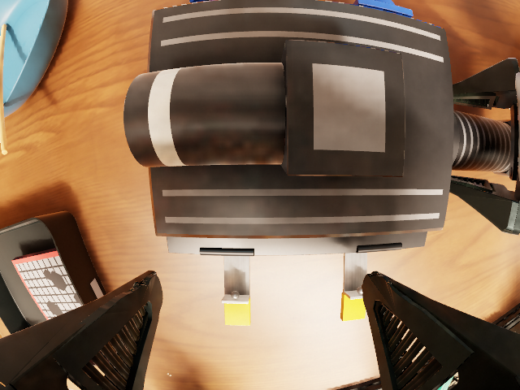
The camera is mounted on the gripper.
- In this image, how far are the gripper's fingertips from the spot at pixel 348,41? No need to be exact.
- 4 inches
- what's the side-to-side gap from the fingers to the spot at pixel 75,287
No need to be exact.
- Left 7 inches
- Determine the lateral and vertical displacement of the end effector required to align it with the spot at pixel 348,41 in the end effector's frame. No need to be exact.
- Right 1 inch, up 4 inches
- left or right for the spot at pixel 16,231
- Left
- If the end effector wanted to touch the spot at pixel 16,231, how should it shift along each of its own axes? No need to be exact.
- Left 12 inches, then down 2 inches, then forward 4 inches
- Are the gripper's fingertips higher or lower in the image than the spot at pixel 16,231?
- Lower
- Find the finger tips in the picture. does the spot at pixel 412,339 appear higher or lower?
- Lower
